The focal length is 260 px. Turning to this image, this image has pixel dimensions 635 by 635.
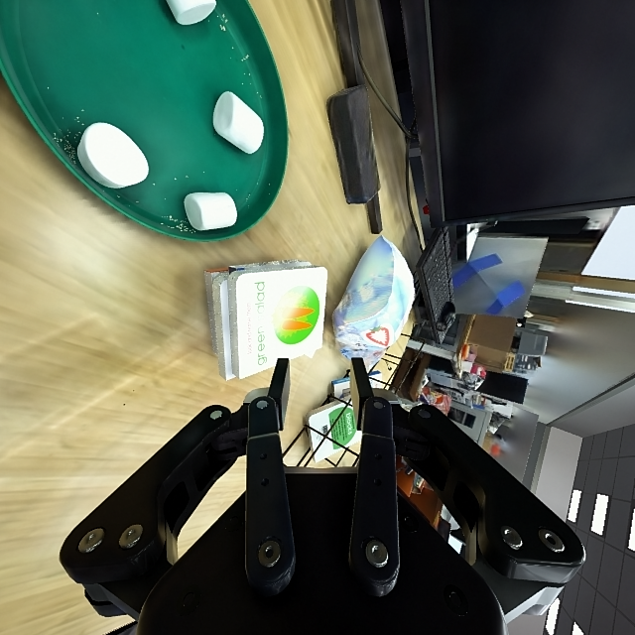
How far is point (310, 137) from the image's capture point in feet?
0.97

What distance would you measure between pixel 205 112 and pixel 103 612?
0.28 m

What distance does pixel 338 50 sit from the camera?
299 millimetres

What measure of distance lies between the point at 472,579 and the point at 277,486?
5.3 centimetres

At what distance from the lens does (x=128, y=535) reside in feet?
0.23

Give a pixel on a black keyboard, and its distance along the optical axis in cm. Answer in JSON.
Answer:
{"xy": [433, 261], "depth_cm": 54.7}

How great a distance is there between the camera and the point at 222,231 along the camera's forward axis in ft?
0.74

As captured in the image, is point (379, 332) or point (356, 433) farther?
point (356, 433)

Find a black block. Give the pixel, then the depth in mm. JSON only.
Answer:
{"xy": [362, 186], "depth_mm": 350}

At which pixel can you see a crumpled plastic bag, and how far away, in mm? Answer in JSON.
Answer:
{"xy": [379, 326], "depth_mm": 354}

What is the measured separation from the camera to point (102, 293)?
0.18 m

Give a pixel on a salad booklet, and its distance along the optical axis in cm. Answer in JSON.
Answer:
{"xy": [261, 305], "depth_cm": 21.2}

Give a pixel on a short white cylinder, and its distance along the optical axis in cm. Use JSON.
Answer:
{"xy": [108, 153], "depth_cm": 14.5}

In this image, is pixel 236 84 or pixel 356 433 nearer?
pixel 236 84

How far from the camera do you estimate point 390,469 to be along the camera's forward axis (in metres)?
0.08

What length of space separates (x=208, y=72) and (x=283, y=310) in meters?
0.19

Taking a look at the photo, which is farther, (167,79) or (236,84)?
(236,84)

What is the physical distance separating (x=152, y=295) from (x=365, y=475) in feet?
0.68

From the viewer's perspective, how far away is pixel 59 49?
14.0cm

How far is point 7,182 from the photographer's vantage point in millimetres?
140

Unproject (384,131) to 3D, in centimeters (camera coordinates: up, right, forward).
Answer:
(29.7, 10.7, 41.3)

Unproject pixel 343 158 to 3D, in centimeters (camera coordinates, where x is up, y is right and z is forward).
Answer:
(20.6, 3.4, 33.5)
